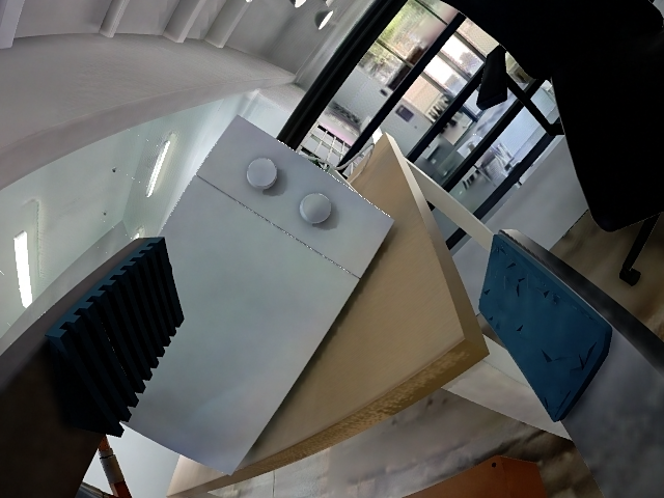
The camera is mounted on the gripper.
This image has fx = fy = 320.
- the surface at (426, 359) observed depth (millimeters): 241
- which nearer the surface at (643, 218) or the surface at (495, 75): surface at (643, 218)
- Distance (the surface at (426, 359), the surface at (277, 217)) (millimeters): 240
- farther from viewpoint the surface at (557, 95) vs the surface at (465, 490): surface at (557, 95)
- the surface at (277, 217) camera distance (millimeters): 384
- the surface at (291, 182) observed depth (millimeters): 384
- the surface at (643, 218) / the surface at (291, 182) distance (millimeters): 655
- 3D distance between the surface at (557, 95) and the surface at (465, 490) (millimeters): 1044
